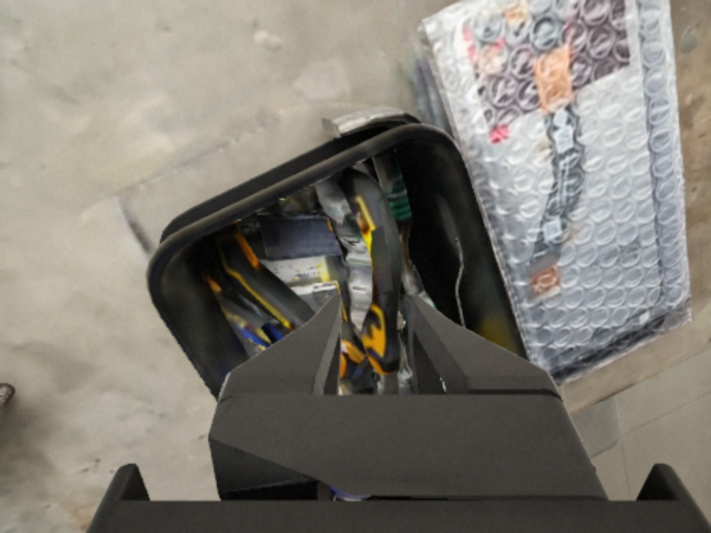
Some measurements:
Operator: Hey, which is nearer the camera, pixel (707, 100) or pixel (363, 226)? Answer in a sentence.
Robot: Pixel (363, 226) sits closer.
Operator: depth check: pixel (547, 442) vs pixel (418, 385), which is farther
Answer in a sentence.
Robot: Pixel (418, 385) is deeper.
Operator: Depth of pixel (50, 18) from the viewer? Answer in a sentence.
Robot: It's about 15.6 centimetres away.
Operator: Estimate the distance between the camera and pixel (185, 465). Tell me briefly.
Robot: Around 22.7 centimetres.
Operator: Estimate, in the real 3D scene, the distance from pixel (547, 442) to pixel (50, 18). Tell me briefly.
Robot: approx 18.8 centimetres
Operator: How much distance separates the camera from pixel (265, 46)? Tell me briefly.
Robot: Looks like 17.4 centimetres.
